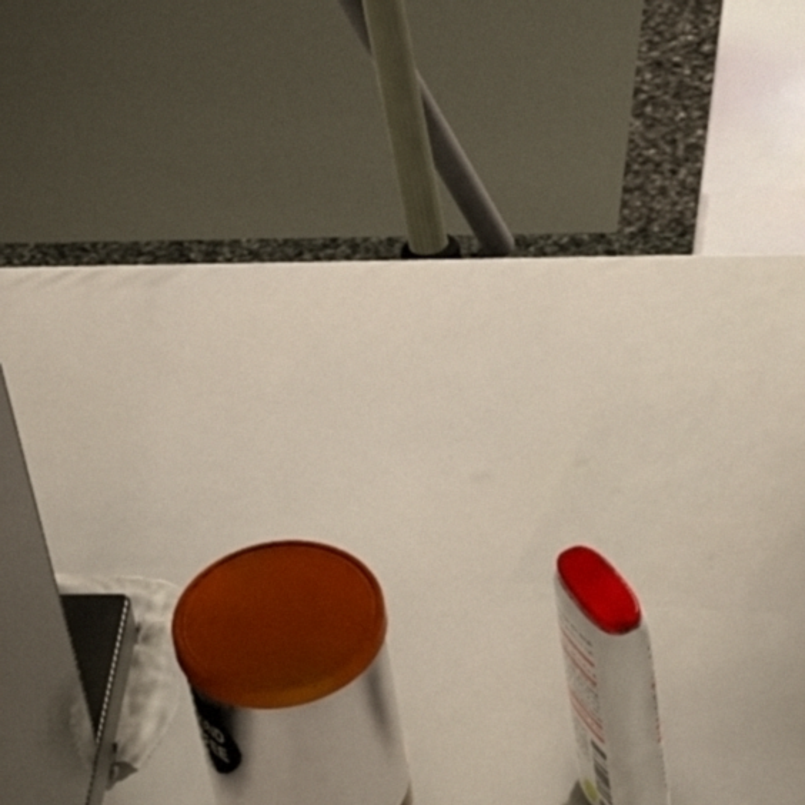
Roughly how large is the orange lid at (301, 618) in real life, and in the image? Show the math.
True span ≈ 7.6 cm
Edges: (174, 650), (383, 598)
Span in the image = √((383 - 174)² + (650 - 598)²) = 215 px
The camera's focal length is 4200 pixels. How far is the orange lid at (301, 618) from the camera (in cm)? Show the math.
Depth = focal length · true span / span in the image = 4200 · 7.6 / 215 = 148.5 cm
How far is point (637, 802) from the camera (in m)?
1.545
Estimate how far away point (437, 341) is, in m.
1.778
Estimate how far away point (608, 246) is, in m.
3.197
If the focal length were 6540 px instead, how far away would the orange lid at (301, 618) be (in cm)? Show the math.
Depth = focal length · true span / span in the image = 6540 · 7.6 / 215 = 231.2 cm
